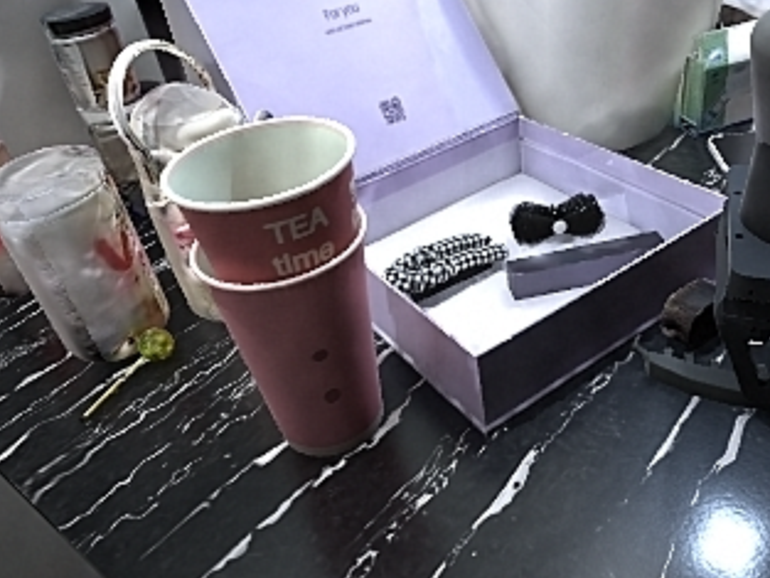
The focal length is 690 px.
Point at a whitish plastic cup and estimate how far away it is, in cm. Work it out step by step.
Position in the image: (72, 193)
Edge pixels: (28, 155), (129, 356)
Apparent span = √((129 − 28)² + (356 − 155)²) = 225 px
Real span ≈ 15.4 cm
Distance from the camera = focal length × real span ÷ apparent span = 690 × 15.4 ÷ 225 = 47.2 cm
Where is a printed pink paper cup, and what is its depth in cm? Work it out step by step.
Position in the image: (271, 217)
Edge pixels: (184, 218), (353, 184)
Apparent span = √((353 − 184)² + (218 − 184)²) = 172 px
Real span ≈ 7.7 cm
Distance from the camera = focal length × real span ÷ apparent span = 690 × 7.7 ÷ 172 = 30.9 cm
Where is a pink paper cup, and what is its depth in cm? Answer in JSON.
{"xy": [306, 389], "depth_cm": 36.7}
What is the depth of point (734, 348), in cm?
34.6
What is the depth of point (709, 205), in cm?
47.9
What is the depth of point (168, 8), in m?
0.589
